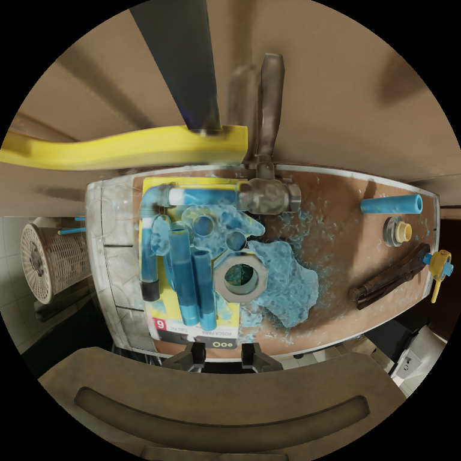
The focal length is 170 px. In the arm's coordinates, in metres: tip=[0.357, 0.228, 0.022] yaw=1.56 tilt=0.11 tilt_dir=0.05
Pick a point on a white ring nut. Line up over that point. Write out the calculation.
White ring nut: pixel (233, 257)
Where the gripper would land: (225, 309)
Error right in the image ≈ 0.009 m
Error up in the image ≈ 0.073 m
Image right, in the arm's axes = (cos(yaw), sin(yaw)) = (cos(1.56), sin(1.56)) = (0.011, 1.000)
Image up, in the arm's axes = (-sin(yaw), cos(yaw)) = (-1.000, 0.011)
Move = error right * image right + error up * image up = 0.009 * (0.011, 1.000) + 0.073 * (-1.000, 0.011) = (-0.073, 0.010) m
New position = tip + move = (0.357, 0.228) + (-0.073, 0.010) = (0.284, 0.238) m
Length of the move = sqrt((-0.073)^2 + 0.010^2) = 0.074 m
Lined up before the move (within 0.02 m)? 0.074 >= 0.02, so no
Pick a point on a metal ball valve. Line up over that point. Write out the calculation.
Metal ball valve: pixel (275, 196)
Where the gripper would land: (225, 309)
Error right in the image ≈ 0.049 m
Error up in the image ≈ 0.133 m
Image right, in the arm's axes = (cos(yaw), sin(yaw)) = (cos(1.56), sin(1.56)) = (0.011, 1.000)
Image up, in the arm's axes = (-sin(yaw), cos(yaw)) = (-1.000, 0.011)
Move = error right * image right + error up * image up = 0.049 * (0.011, 1.000) + 0.133 * (-1.000, 0.011) = (-0.132, 0.050) m
New position = tip + move = (0.357, 0.228) + (-0.132, 0.050) = (0.225, 0.278) m
Length of the move = sqrt((-0.132)^2 + 0.050^2) = 0.141 m
Lined up before the move (within 0.02 m)? 0.141 >= 0.02, so no
